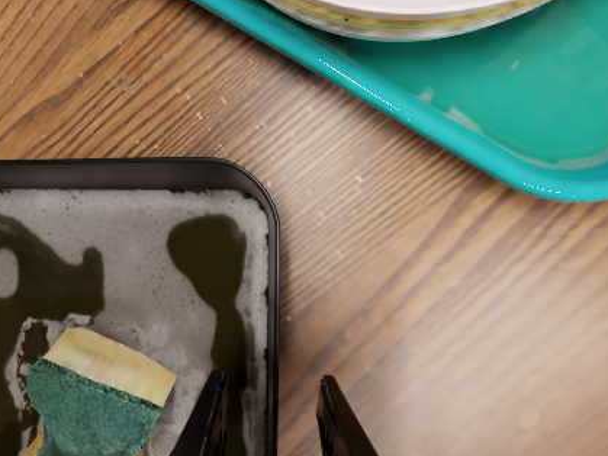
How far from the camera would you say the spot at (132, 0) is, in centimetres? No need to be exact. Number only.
15
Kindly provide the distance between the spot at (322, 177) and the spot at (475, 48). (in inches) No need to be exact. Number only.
3
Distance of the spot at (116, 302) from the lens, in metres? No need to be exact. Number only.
0.15
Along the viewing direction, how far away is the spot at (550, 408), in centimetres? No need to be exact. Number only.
15
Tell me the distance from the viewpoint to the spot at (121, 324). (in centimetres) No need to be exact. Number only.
15
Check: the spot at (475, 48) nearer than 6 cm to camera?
No
